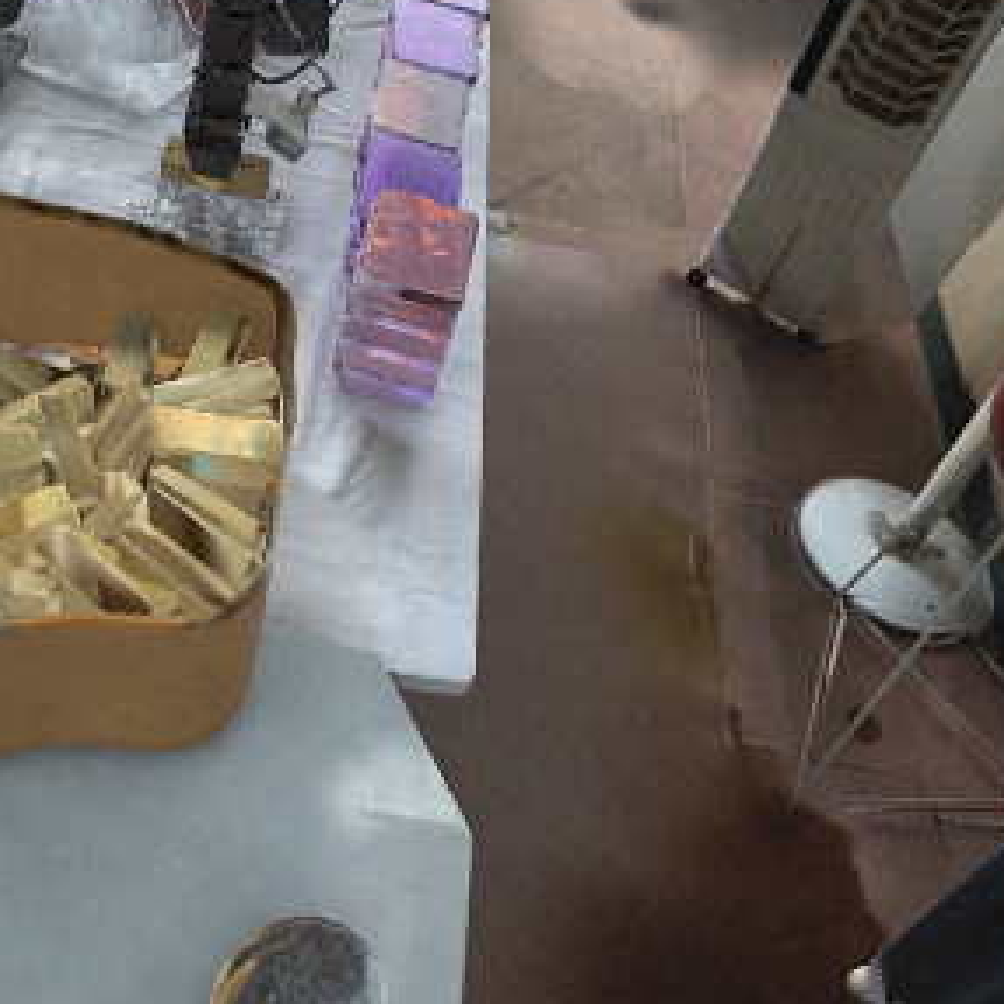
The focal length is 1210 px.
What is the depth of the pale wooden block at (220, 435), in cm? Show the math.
Real size ≈ 10.7 cm
Edges: (150, 425), (279, 444)
Size in the image = sqrt((279 - 150)^2 + (444 - 425)^2) = 130 px
Depth = focal length * real size / size in the image = 1210 * 10.7 / 130 = 99.6 cm
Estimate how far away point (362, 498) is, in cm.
127.7
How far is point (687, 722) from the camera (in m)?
2.125
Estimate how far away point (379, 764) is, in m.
1.094
